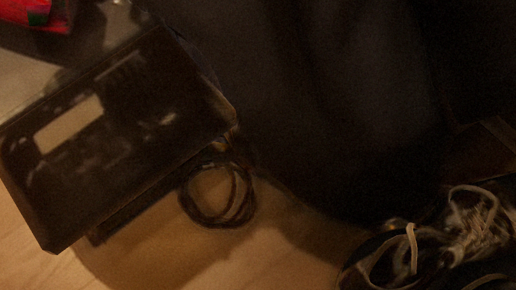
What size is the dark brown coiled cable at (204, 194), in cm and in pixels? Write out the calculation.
Real span: about 8.7 cm
Endpoints: (177, 194), (255, 196)
Span in pixels = sqrt((255 - 177)^2 + (196 - 194)^2) = 78 px
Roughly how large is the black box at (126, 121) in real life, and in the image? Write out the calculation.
Real span: about 14.7 cm
Endpoints: (14, 203), (200, 68)
Span in pixels = sqrt((200 - 14)^2 + (203 - 68)^2) = 230 px
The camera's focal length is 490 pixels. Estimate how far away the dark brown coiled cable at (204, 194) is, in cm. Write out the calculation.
Depth = focal length * real span / span in pixels = 490 * 8.7 / 78 = 54.7 cm
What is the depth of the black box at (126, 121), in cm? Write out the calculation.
Depth = focal length * real span / span in pixels = 490 * 14.7 / 230 = 31.3 cm
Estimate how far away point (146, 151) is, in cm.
30.5
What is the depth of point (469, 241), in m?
0.411
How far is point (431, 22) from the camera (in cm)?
32.3
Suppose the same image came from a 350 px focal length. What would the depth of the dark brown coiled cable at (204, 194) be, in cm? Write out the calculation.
Depth = focal length * real span / span in pixels = 350 * 8.7 / 78 = 39.0 cm
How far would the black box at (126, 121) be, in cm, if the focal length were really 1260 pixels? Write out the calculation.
Depth = focal length * real span / span in pixels = 1260 * 14.7 / 230 = 80.5 cm
